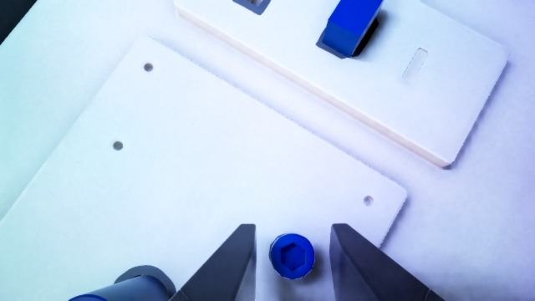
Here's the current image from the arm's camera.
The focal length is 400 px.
Q1. In the wrist-mounted camera's picture, how far above or below the tool's aim does the blue rectangular plug appear?
A1. Move 5.2 cm up.

Q2. how much the gripper must go left-right, up-down and front-back for touching the spot at 526,30?
A2. I'd say 9.4 cm to the right, 4.8 cm up and 7.1 cm forward.

Q3. Say whether the blue rectangular plug is left of the gripper.
A3. Nope

Q4. How far laterally do the gripper fingers have to travel to be aligned with the spot at 478,229?
A4. It comes to 6.7 cm to the right.

Q5. Which direction, left or right, aligns the end effector with the spot at 23,47?
A5. The spot at 23,47? left.

